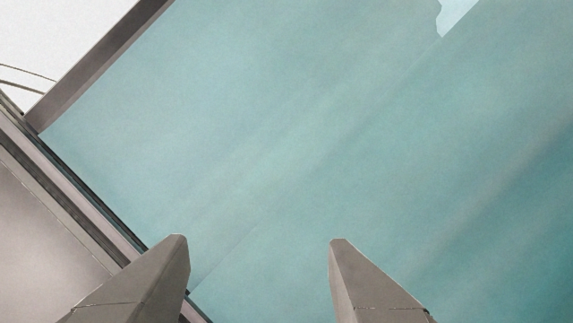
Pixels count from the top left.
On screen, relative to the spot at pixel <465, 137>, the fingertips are lower.
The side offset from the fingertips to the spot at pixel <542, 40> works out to 15.1 cm right.
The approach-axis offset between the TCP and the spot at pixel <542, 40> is 19.3 cm.
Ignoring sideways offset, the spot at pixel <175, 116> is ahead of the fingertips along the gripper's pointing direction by 17.1 cm.
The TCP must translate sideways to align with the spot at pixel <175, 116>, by 5.8 cm left.
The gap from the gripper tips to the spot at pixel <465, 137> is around 20.9 cm.
